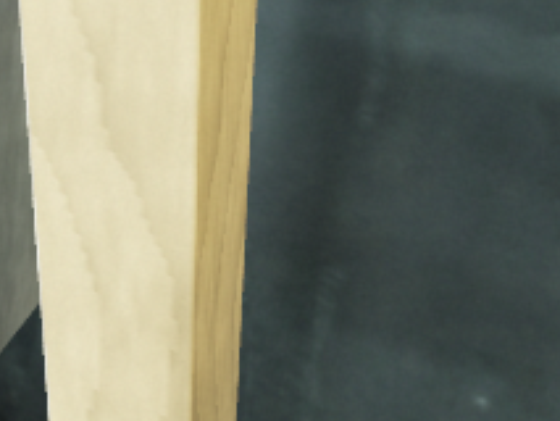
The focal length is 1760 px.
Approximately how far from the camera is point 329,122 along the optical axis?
30.7 cm

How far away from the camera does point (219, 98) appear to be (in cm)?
9.6

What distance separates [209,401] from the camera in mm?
113

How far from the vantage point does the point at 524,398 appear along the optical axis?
32.2cm

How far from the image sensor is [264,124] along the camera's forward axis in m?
0.311

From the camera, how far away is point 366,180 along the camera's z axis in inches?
12.20

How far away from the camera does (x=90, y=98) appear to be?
0.309ft

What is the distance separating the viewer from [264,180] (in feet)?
1.037
